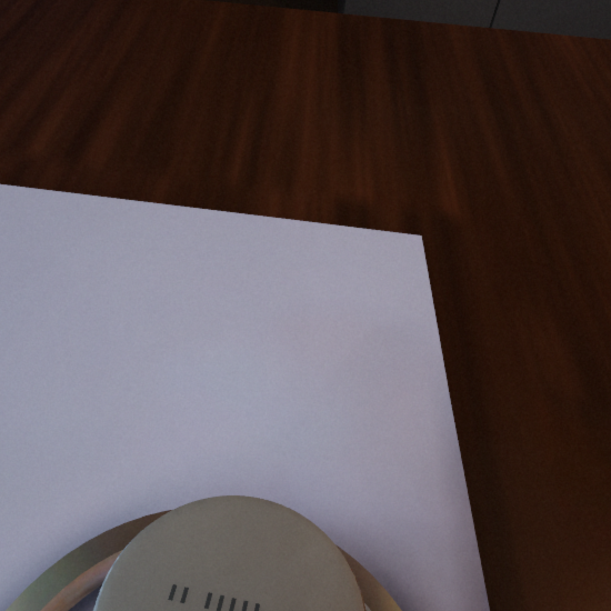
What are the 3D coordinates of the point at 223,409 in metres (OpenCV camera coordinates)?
(-0.022, 0.029, 0.181)

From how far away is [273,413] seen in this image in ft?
0.60

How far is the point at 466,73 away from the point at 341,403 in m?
0.24

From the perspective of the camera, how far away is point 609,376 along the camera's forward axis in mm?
211

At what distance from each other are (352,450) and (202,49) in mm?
243

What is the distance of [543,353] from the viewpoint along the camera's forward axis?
0.21 metres

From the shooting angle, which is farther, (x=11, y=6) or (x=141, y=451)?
(x=11, y=6)

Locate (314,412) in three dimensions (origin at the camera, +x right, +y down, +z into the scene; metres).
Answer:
(0.003, 0.030, 0.184)

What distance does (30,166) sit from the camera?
0.819 feet

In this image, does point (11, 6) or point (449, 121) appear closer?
point (449, 121)

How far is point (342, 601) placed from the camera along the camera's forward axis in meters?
0.09

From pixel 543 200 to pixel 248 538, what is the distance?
8.85 inches

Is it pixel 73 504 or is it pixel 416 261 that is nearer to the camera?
pixel 73 504

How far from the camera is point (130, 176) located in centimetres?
25.3

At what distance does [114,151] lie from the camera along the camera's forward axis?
263 millimetres

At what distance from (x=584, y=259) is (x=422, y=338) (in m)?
0.09

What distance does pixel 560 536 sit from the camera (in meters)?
0.17

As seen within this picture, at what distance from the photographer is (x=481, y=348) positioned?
8.37 inches

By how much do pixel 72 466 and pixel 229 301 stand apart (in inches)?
2.79

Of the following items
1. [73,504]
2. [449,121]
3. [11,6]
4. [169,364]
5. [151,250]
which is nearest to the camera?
[73,504]

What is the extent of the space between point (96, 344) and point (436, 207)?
0.14m

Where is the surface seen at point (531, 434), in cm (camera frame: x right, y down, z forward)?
(6.5, 3.7, 19.1)

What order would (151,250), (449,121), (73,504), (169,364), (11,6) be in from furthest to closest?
(11,6) → (449,121) → (151,250) → (169,364) → (73,504)
